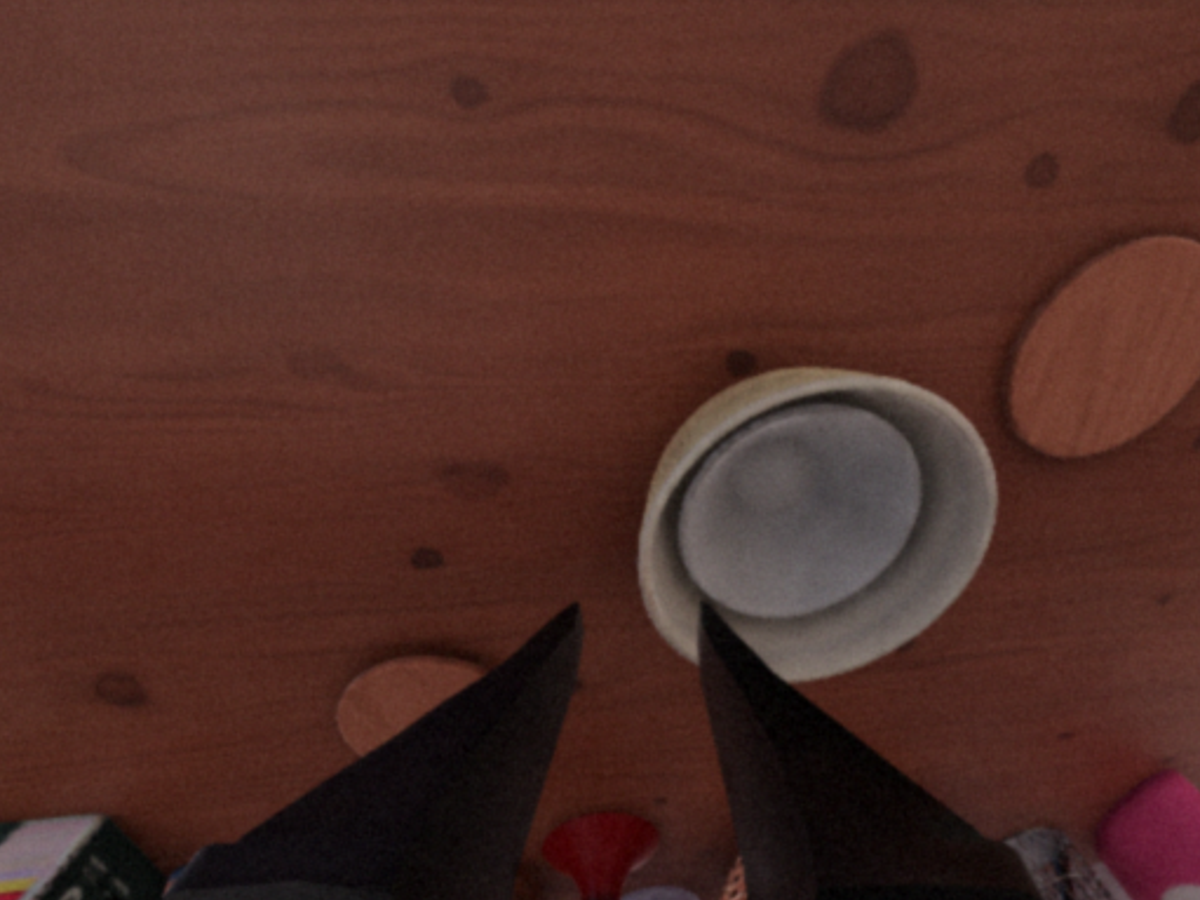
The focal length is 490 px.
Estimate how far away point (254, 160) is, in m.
0.142
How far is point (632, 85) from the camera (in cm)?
14.3
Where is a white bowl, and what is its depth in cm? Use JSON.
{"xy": [839, 504], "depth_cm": 20.1}
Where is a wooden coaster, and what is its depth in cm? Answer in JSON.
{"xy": [1086, 337], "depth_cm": 19.1}
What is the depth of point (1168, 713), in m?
0.340
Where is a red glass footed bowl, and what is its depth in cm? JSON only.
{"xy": [588, 858], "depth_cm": 31.3}
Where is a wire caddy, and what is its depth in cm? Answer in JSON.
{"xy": [1029, 842], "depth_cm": 40.5}
